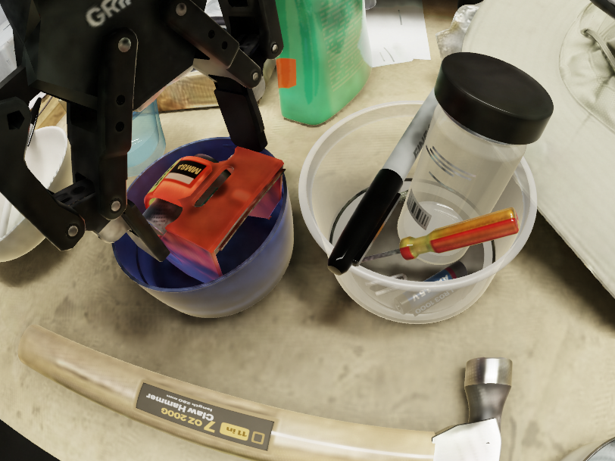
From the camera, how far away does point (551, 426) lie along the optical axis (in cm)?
14.2

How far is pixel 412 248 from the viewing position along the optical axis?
17.2cm

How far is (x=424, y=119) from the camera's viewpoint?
6.60 inches

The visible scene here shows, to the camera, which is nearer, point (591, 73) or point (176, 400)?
point (176, 400)

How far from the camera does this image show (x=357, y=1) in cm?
24.4

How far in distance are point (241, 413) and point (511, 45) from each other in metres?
0.30

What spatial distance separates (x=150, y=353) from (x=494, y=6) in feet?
1.20

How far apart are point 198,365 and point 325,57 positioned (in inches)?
8.74

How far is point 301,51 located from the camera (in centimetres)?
24.0

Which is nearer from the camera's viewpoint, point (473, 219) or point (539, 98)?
point (539, 98)

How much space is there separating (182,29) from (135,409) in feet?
0.57

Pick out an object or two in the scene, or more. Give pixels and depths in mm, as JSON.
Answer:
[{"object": "marker", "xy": [379, 210], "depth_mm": 143}, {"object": "orange red tape dispenser", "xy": [241, 183], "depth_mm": 162}, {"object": "hammer", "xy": [210, 412], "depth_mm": 154}]

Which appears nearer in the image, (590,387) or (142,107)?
(142,107)

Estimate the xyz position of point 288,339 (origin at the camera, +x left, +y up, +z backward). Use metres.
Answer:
(0.011, -0.060, -0.194)

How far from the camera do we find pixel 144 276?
0.20 metres

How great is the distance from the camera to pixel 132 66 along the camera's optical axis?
0.330 feet

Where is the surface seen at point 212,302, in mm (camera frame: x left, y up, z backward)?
(48, -37, -180)

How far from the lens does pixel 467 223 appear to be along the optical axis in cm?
15.2
